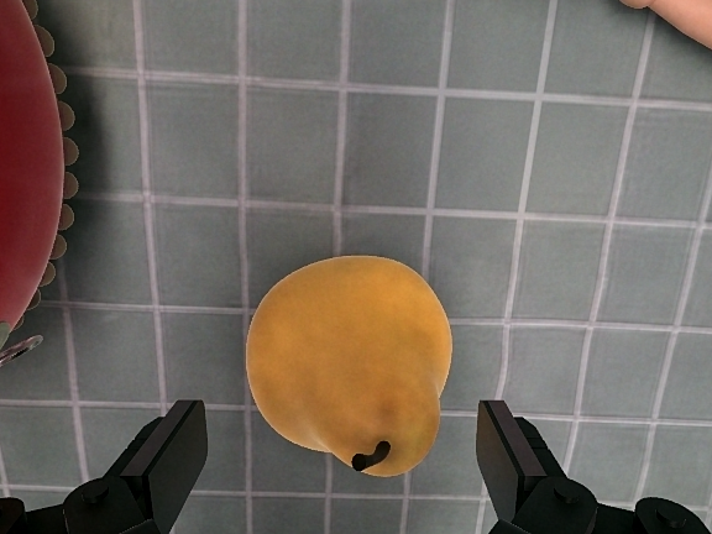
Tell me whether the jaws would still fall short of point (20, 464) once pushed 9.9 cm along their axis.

no

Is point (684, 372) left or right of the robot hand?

From what I can see, right.

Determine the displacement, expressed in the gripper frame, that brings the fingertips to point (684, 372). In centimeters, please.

Move the gripper 15.9 cm to the right, 1.8 cm down and 6.7 cm forward.

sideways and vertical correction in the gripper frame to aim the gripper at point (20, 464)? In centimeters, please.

In the gripper frame, pointing the fingers straight at point (20, 464) calls for a shift of 16.0 cm to the left and 6.3 cm down.

